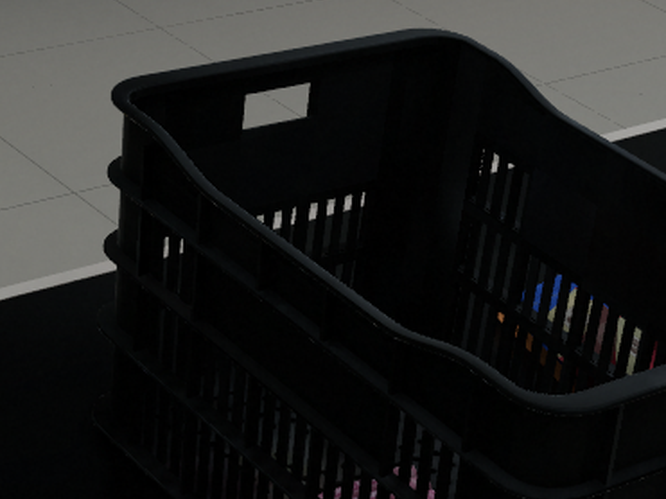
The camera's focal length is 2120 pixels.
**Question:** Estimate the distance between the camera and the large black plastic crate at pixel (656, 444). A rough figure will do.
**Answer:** 145 cm

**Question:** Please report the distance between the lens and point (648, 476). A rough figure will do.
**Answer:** 146 cm

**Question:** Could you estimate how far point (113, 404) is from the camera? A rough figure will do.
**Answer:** 186 cm

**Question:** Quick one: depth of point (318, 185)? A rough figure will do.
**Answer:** 193 cm

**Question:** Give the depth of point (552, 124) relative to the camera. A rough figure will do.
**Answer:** 183 cm

